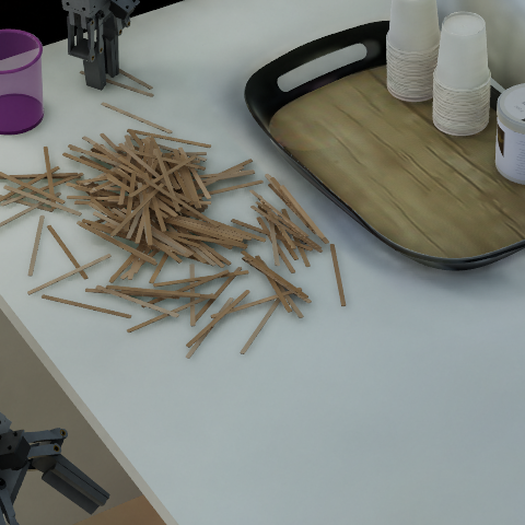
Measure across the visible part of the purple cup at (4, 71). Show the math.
Actual size ~ 12.9 cm
Endpoints: (3, 29), (6, 135)
Size in pixels = sqrt((6 - 3)**2 + (135 - 29)**2) = 106 px
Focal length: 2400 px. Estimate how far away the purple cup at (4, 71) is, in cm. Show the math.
Depth = focal length * actual size / size in pixels = 2400 * 12.9 / 106 = 292.1 cm
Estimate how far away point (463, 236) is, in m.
2.725
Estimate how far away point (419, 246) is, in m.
2.714
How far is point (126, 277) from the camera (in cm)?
268.4
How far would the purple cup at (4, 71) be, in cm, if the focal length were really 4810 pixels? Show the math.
Depth = focal length * actual size / size in pixels = 4810 * 12.9 / 106 = 585.4 cm
